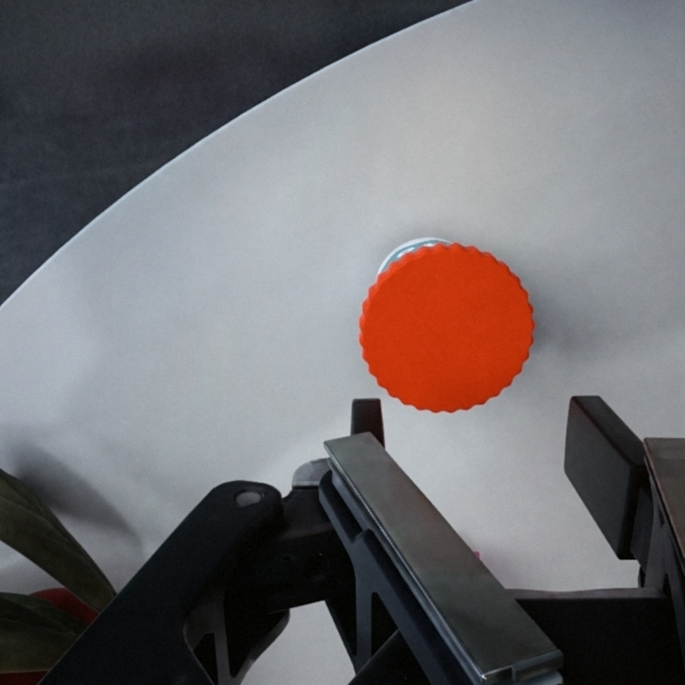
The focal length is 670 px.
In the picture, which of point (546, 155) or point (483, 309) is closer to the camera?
point (483, 309)

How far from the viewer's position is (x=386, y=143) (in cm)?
23.0

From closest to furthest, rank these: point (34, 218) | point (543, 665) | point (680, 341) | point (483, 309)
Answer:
point (543, 665) < point (483, 309) < point (680, 341) < point (34, 218)

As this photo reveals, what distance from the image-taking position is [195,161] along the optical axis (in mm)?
232

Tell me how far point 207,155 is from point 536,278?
12.6cm

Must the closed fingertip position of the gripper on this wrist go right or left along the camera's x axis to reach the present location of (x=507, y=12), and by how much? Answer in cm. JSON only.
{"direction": "right", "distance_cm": 2.0}

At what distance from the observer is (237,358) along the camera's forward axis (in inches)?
10.09

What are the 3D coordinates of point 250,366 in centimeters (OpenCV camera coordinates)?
(-3.6, 0.9, 25.7)

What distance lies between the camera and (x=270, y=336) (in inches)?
9.98

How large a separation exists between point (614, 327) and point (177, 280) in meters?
0.16

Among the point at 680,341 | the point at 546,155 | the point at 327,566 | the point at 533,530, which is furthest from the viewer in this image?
the point at 533,530

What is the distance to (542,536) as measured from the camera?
28.2cm

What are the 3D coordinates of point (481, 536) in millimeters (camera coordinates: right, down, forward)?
(59, 82, 282)

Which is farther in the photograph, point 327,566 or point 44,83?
point 44,83

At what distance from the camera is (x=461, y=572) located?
84 millimetres

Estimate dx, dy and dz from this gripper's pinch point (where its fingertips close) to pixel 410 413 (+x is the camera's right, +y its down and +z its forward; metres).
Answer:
(-0.007, 0.006, 0.092)

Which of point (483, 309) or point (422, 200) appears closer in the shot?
point (483, 309)

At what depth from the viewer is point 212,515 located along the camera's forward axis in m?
0.11

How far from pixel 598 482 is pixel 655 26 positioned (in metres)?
0.16

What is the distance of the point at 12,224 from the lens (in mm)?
1007

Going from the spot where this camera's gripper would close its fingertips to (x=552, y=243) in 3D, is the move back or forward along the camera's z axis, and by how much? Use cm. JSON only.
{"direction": "forward", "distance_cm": 7.0}

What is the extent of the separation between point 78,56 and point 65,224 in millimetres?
238

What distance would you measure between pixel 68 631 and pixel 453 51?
0.765 ft

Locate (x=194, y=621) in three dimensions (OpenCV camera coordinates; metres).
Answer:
(-0.021, 0.039, 0.094)

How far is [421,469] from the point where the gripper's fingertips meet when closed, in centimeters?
10.5

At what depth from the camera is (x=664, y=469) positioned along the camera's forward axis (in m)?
0.11

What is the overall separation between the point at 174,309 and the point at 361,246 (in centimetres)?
7.4
